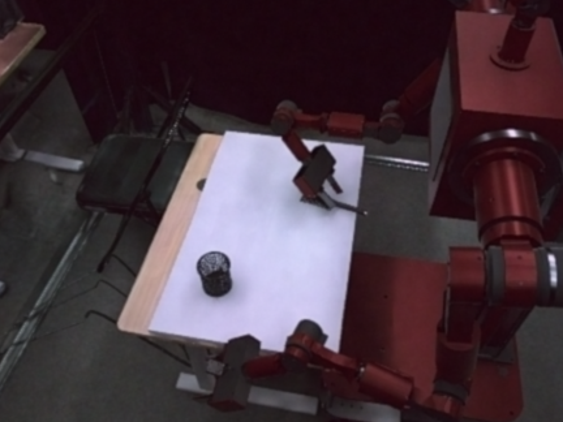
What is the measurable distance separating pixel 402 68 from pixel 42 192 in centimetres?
182.1

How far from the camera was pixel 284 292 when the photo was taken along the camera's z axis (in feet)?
4.71

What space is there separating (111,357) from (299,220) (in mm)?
970

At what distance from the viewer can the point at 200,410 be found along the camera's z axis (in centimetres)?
185.7

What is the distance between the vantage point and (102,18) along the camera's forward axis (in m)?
2.26

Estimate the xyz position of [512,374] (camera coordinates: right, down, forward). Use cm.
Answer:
(70.9, 50.1, 157.3)

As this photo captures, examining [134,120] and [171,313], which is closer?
[171,313]

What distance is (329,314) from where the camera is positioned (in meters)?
1.39

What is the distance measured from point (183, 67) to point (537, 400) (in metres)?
2.22

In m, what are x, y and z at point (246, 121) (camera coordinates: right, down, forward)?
(-0.190, -0.491, 2.860)

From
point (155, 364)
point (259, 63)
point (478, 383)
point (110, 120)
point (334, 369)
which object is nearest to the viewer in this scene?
point (334, 369)

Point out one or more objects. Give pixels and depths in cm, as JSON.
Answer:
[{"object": "black mesh cup", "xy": [223, 285], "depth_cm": 144.9}, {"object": "folding chair", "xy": [146, 166], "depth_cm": 206.2}]

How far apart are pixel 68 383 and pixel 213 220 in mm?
905

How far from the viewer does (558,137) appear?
2.741ft

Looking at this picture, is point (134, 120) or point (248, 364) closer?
point (248, 364)

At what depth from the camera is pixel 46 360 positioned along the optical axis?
1.99m

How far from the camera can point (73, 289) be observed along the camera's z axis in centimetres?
219.3

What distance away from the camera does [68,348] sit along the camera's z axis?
202.3cm
